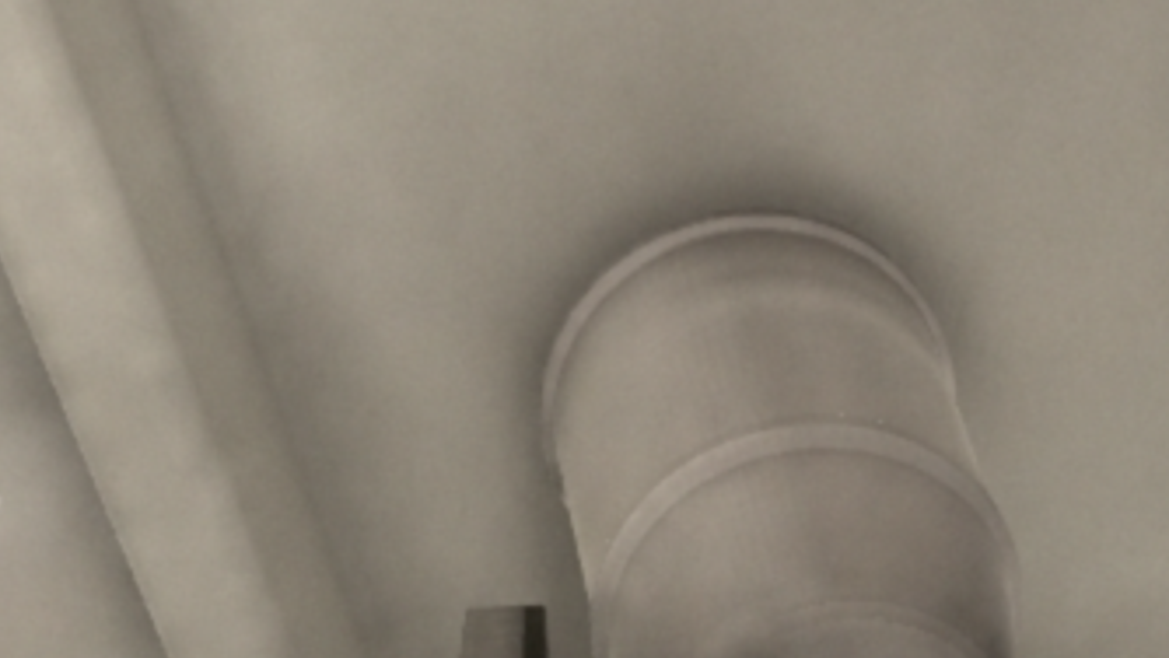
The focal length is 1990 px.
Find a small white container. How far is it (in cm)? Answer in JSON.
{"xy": [754, 369], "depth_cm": 18.0}
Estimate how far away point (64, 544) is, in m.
0.232
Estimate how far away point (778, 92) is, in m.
0.206
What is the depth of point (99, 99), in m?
0.184
